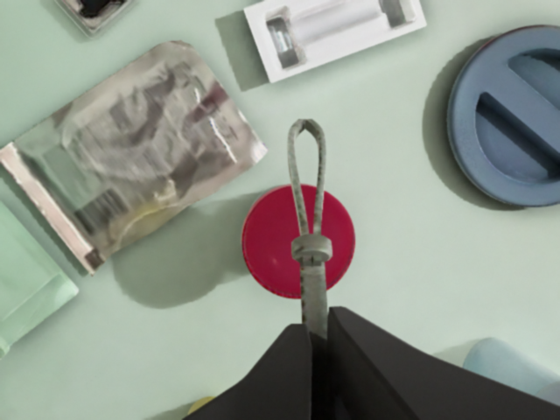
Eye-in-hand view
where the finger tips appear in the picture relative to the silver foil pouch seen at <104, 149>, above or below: Below.
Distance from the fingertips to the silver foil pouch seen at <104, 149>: 22 centimetres.
